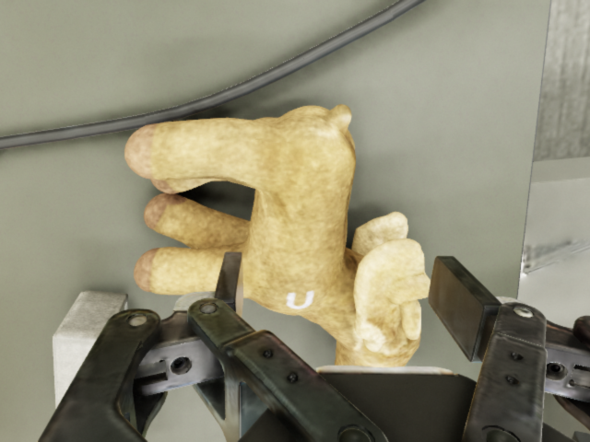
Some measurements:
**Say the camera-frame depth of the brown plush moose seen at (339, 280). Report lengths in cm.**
22.3 centimeters

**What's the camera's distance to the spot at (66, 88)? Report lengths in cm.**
21.9 centimeters

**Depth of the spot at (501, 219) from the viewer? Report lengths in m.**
0.269 meters

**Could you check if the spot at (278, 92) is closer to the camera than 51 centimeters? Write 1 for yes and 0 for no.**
1

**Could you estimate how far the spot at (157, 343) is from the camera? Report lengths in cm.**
10.8 centimeters

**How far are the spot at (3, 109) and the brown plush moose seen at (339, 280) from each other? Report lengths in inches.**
8.1 inches

